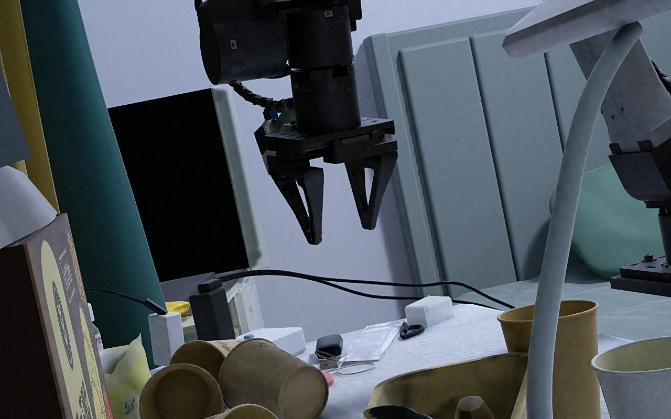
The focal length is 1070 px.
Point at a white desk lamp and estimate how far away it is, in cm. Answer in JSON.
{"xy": [574, 27], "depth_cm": 43.0}
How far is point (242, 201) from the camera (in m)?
2.49
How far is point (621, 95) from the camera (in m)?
1.02
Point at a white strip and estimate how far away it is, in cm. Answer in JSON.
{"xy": [374, 349], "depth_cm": 113.3}
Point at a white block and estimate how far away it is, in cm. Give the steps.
Pixel: (432, 305)
Endpoints: (407, 320), (451, 301)
Apparent span = √((451 − 407)² + (320 − 301)²) = 48 px
Physical span ≈ 5.5 cm
Distance = focal length × physical span / apparent span = 1070 × 5.5 / 48 = 122.6 cm
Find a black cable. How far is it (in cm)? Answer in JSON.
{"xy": [255, 271], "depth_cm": 124.1}
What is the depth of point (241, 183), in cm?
249.1
